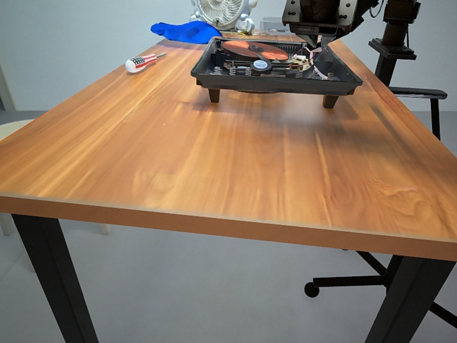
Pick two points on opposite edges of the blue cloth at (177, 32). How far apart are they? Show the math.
Physical size ≈ 20.3 cm
Edge pixels: (153, 32), (220, 32)
Apparent size = 220 - 153 = 67 px
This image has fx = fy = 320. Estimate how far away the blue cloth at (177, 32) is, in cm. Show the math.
Depth = focal length × physical size / apparent size = 320 × 20.3 / 67 = 97.0 cm
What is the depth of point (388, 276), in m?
1.00
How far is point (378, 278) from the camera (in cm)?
101.3
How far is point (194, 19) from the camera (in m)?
1.20
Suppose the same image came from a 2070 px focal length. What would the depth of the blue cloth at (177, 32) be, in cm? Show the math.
Depth = focal length × physical size / apparent size = 2070 × 20.3 / 67 = 627.2 cm
